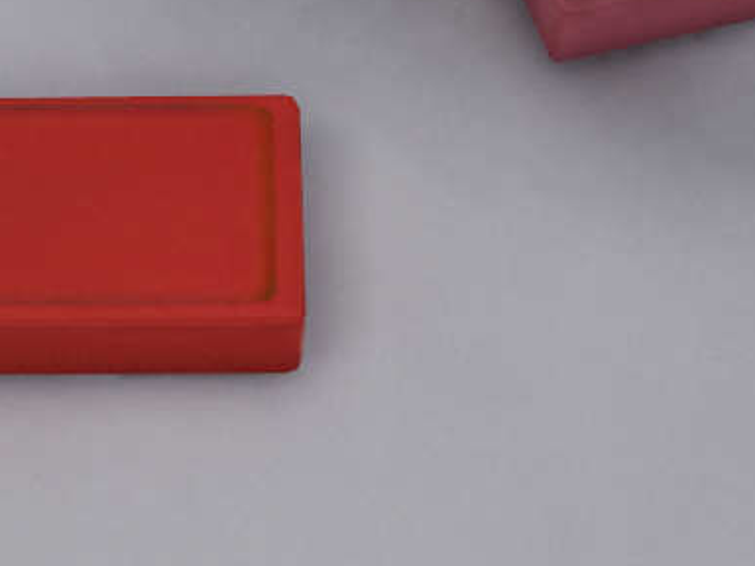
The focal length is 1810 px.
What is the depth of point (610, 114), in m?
0.218
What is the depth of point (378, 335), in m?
0.206
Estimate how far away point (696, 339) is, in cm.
20.4
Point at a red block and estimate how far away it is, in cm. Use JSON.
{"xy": [89, 181], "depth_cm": 20.0}
